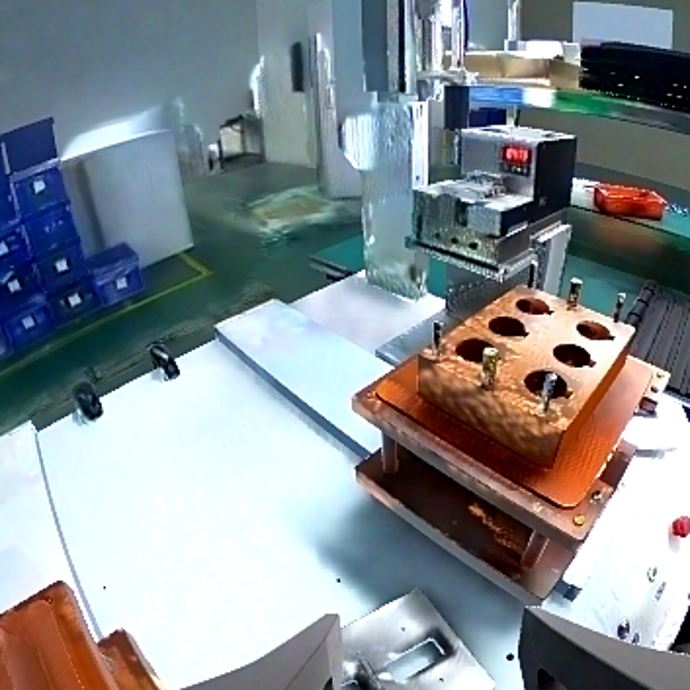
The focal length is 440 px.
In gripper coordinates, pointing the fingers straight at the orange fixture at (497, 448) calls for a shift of 2.2 in right and 0.4 in down.
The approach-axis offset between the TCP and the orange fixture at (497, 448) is 7.8 in.
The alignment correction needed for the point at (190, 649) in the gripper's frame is 7.2 in left and 7.9 in down.
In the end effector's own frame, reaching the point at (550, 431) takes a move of 3.2 in right, 0.3 in up and 6.4 in forward.
